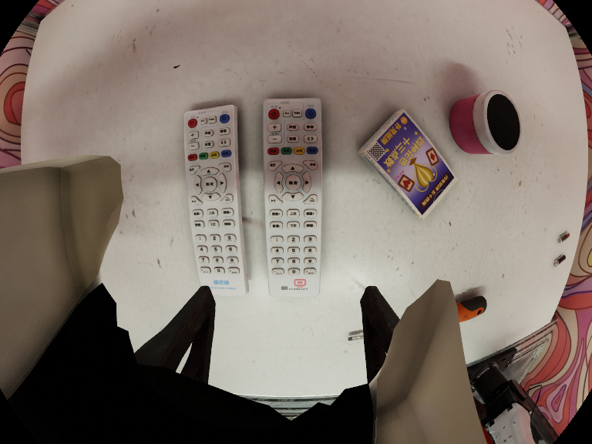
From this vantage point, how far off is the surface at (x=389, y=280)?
About 23.8 cm
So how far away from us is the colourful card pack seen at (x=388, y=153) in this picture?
About 18.6 cm
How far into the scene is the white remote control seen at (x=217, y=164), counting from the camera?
About 19.0 cm
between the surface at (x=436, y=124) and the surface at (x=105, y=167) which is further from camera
The surface at (x=436, y=124)
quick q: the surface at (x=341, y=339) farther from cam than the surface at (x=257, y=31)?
Yep
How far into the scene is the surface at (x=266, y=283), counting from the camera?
About 23.8 cm
